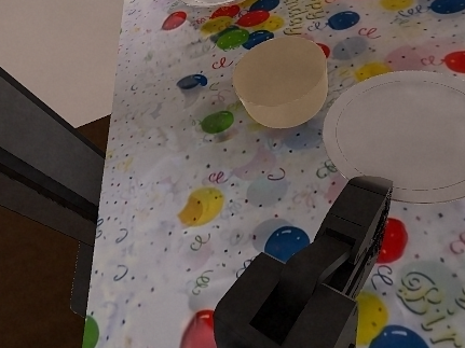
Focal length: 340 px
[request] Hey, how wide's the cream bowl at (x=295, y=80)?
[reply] 10.8 cm
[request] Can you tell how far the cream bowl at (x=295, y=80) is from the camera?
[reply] 43.5 cm
